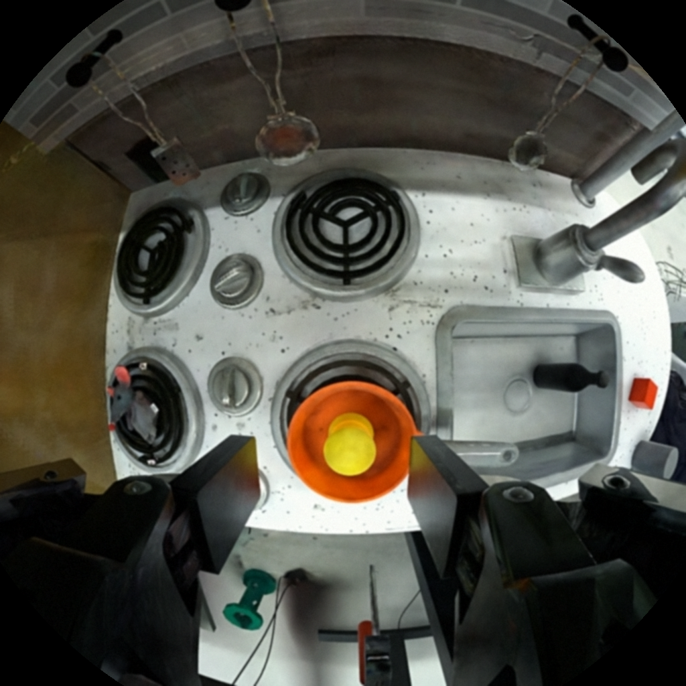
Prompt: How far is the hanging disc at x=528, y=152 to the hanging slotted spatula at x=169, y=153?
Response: about 295 mm

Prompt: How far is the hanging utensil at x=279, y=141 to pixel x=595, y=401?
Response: about 434 mm

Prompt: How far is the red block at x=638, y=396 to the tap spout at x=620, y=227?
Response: about 229 mm

